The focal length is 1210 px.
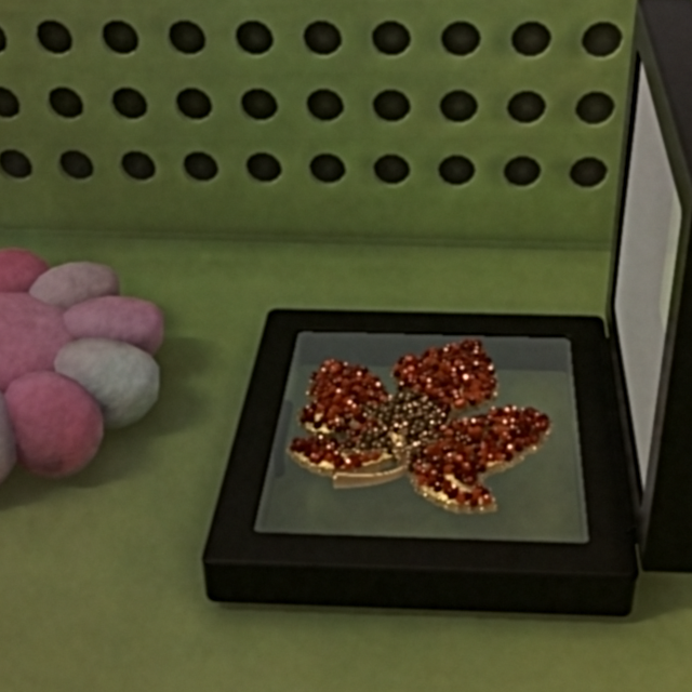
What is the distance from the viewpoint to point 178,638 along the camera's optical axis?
0.19 meters

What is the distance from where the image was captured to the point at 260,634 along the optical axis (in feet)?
0.63

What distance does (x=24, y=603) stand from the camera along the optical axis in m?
0.20

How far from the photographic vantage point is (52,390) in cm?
21.8

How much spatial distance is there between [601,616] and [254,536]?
0.06m

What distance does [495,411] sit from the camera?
0.691 feet

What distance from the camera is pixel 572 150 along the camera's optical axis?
0.868ft

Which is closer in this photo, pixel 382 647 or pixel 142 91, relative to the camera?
pixel 382 647

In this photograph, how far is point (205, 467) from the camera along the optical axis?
22.4cm

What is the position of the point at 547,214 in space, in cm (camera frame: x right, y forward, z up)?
(4.6, 27.4, 3.0)

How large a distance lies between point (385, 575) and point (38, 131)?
144 mm

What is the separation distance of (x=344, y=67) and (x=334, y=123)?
14mm

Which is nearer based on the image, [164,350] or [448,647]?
[448,647]

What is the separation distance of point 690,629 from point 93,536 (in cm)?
10.0

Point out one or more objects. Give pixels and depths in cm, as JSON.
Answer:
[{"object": "red orange brooch", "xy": [417, 411], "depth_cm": 21.1}]

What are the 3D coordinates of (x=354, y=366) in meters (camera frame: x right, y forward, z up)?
(0.002, 0.225, -0.004)

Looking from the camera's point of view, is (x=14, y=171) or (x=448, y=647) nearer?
(x=448, y=647)

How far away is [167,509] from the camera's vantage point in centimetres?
21.6
